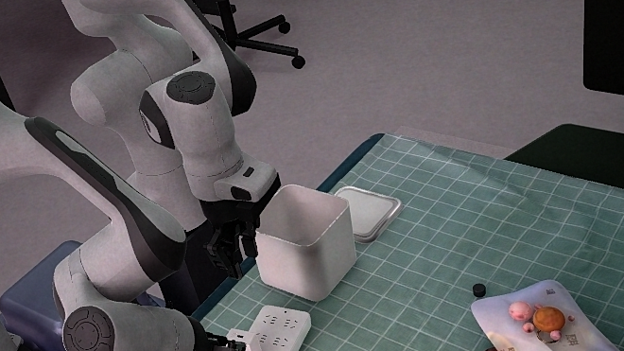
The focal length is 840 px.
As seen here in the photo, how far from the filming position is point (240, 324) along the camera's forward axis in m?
1.488

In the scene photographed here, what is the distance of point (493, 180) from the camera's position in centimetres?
168.7

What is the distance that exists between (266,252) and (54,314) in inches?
16.33

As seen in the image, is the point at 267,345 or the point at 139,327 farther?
the point at 267,345

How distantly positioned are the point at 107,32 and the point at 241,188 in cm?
47.1

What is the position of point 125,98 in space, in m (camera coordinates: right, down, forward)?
(-0.333, -0.137, 1.503)

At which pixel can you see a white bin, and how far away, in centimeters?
(312, 256), 143.5 centimeters

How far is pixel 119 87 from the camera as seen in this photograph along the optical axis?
1492 millimetres

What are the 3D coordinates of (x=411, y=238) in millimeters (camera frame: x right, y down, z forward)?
(187, 119, 1591)

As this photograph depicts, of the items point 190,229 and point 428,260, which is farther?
point 190,229

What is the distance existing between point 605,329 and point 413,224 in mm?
416

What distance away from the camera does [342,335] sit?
1.427m

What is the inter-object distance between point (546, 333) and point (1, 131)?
0.830 metres

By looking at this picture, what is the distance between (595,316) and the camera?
4.483 ft

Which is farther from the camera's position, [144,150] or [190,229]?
[190,229]

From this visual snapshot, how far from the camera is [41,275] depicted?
1647mm

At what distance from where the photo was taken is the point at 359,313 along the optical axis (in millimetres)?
1461

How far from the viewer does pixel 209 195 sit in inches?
48.49
